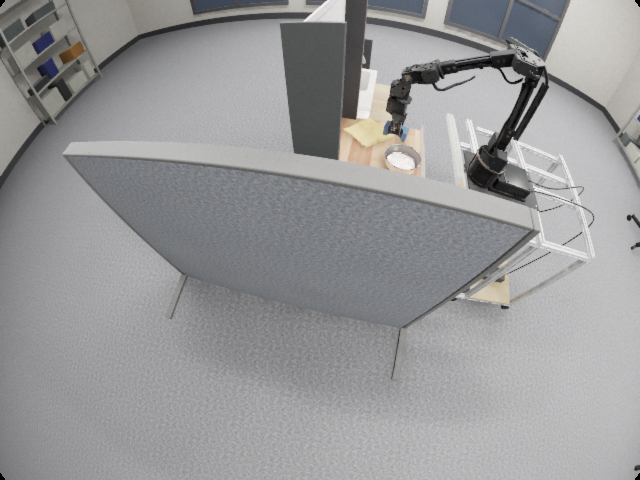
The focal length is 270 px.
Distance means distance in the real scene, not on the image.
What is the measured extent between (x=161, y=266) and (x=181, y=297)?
0.216 m

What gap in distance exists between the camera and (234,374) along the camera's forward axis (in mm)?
984

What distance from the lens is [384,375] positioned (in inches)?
38.60

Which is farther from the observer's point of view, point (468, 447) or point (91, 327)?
point (91, 327)

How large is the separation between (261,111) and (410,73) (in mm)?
1506

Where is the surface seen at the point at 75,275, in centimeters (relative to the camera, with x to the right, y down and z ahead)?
(-148.1, 21.5, 117.3)

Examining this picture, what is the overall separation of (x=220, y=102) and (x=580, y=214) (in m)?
2.286

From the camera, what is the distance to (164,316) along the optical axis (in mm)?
1090

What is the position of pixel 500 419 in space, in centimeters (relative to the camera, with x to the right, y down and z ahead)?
(80.4, 80.0, 83.9)

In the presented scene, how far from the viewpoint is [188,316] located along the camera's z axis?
3.593 feet

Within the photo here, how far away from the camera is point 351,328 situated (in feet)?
3.531

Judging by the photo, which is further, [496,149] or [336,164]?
[496,149]

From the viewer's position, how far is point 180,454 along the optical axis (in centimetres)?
79.6

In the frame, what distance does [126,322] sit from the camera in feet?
3.497

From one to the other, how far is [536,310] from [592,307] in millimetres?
553

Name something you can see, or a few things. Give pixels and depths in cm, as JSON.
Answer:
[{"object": "yellow napkin", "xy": [372, 133], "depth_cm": 74.3}, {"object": "silver metal pan", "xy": [393, 155], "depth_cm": 71.0}]

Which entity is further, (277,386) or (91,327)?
(91,327)

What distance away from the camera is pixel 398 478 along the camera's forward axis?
0.763 metres
